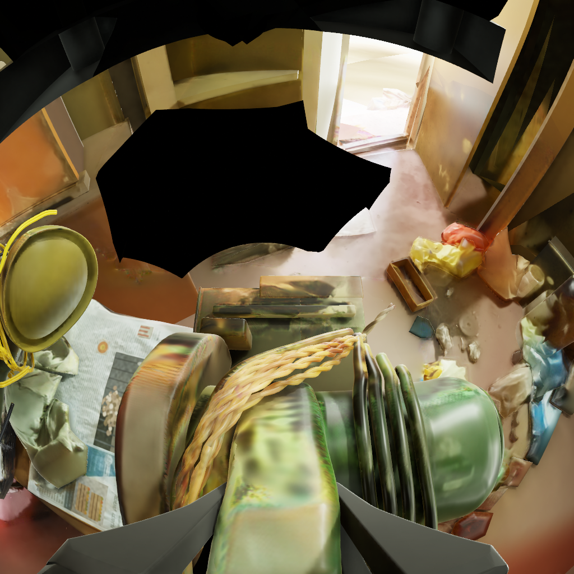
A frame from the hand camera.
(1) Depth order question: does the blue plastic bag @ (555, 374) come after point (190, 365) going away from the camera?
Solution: yes
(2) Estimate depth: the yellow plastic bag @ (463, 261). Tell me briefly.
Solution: It's about 1.368m away.
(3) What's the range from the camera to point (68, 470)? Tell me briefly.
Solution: About 0.320m from the camera.
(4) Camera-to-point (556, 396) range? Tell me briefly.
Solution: Depth: 1.014m.
